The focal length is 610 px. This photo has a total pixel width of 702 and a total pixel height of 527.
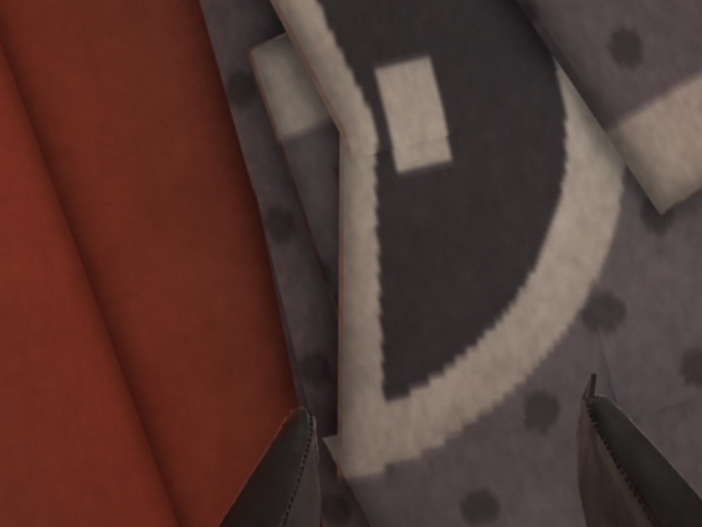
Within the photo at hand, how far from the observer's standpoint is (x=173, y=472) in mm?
177

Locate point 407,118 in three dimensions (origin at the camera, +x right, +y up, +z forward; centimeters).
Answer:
(1.3, 3.2, 13.1)

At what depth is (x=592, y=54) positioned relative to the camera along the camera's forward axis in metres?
0.126

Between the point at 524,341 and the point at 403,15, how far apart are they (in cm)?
7.8

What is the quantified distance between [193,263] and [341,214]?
0.161 ft

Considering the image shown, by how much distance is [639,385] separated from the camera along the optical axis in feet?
0.454

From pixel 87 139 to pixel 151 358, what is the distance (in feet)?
0.198

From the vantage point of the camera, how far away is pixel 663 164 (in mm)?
130

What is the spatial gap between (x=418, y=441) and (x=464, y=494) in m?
0.016

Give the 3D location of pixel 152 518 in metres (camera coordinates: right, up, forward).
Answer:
(-0.048, -0.062, 0.169)

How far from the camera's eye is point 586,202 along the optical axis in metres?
0.134

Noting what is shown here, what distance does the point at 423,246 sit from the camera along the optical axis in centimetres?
13.8

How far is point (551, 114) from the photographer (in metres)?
0.131

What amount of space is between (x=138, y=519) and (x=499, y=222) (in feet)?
0.366

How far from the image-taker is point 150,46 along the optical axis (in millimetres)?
159

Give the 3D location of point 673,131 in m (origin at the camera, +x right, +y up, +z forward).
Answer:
(0.072, 0.030, 0.129)

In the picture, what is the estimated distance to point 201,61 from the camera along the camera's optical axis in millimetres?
158
